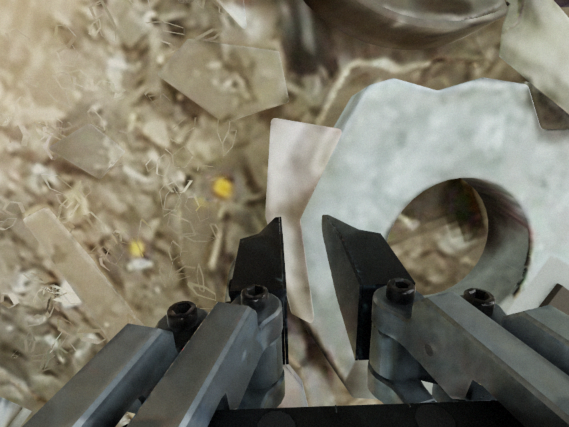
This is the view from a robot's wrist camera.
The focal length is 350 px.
### camera to point <461, 155> distance pls
Answer in centimeters. Roughly is fine.
16

### camera to point <533, 172> distance pls
Answer in centimeters. Roughly is fine.
16

### Of point <299, 277> and point <377, 155>, which has the smaller depth?
point <299, 277>

### farther from camera: point <345, 29> or point <449, 299>?
point <345, 29>

### What distance is point <519, 215> from the camera at? Answer in centimeters. Roughly is fine.
17

